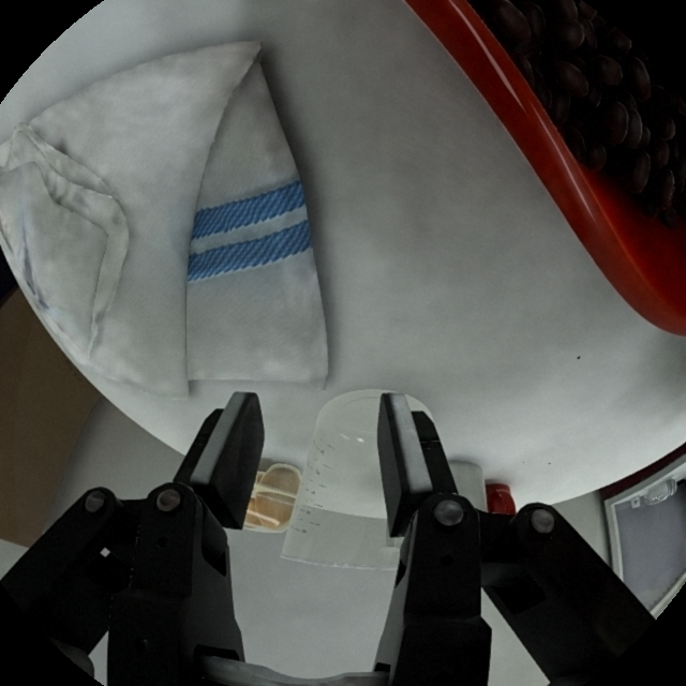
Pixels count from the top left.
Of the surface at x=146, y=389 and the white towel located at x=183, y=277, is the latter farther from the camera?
no

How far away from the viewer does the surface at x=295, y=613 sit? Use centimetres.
about 39.4 cm

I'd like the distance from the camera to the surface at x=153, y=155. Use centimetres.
about 6.4 cm

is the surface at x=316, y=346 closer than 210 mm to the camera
yes

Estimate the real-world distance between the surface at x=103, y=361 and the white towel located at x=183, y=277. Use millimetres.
about 133 mm

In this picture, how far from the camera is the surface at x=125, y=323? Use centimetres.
about 12.4 cm

